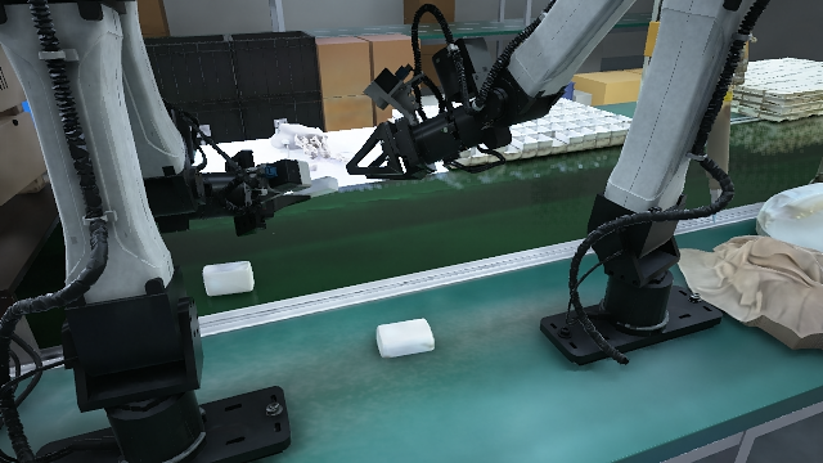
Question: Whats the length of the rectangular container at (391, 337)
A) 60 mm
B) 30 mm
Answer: A

